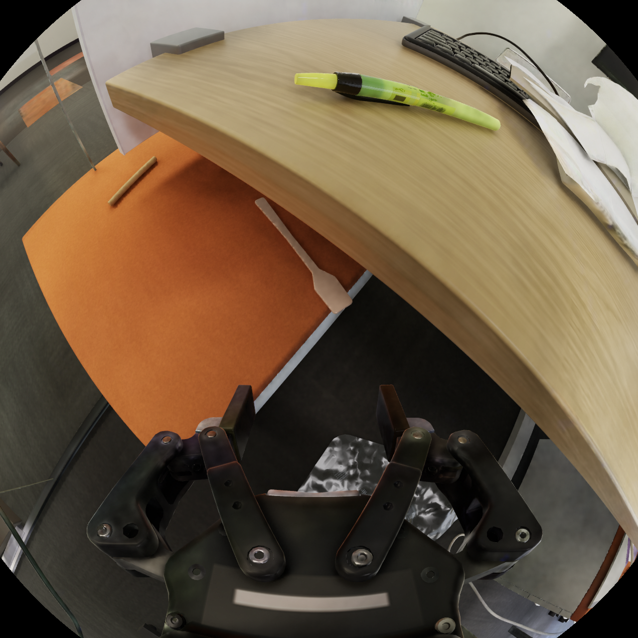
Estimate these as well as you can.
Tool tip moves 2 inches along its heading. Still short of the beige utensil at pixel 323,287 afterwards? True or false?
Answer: True
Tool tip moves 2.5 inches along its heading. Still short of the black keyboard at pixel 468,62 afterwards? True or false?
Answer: True
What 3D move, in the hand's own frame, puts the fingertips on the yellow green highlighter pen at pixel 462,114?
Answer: 3.9 inches right / 7.0 inches up / 1.5 inches forward
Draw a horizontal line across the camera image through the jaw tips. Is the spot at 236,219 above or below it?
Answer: Above
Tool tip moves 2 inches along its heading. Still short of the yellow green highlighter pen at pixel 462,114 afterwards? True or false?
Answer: False
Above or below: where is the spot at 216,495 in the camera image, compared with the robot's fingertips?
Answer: Below
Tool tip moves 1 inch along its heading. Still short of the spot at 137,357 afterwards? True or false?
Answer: True
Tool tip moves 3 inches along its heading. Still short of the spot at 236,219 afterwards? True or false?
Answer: True
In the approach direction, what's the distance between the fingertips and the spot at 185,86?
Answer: 0.7 inches
